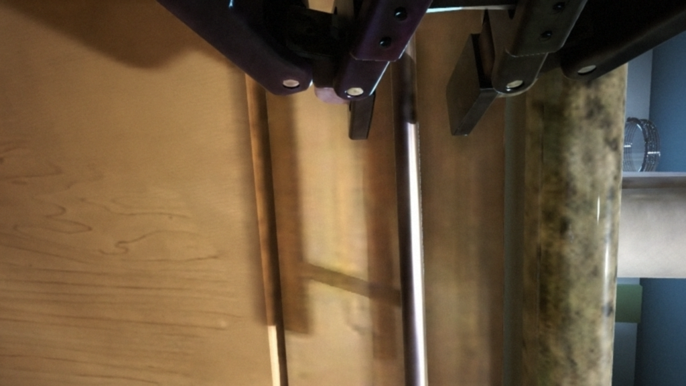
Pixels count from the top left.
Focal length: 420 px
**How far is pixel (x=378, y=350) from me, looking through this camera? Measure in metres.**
0.224

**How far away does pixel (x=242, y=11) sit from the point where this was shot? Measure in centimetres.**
9.0

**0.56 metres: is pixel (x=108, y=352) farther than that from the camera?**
No

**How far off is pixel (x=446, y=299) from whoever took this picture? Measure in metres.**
0.212

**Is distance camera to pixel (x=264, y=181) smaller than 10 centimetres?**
No

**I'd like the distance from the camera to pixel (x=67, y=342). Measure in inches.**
10.4

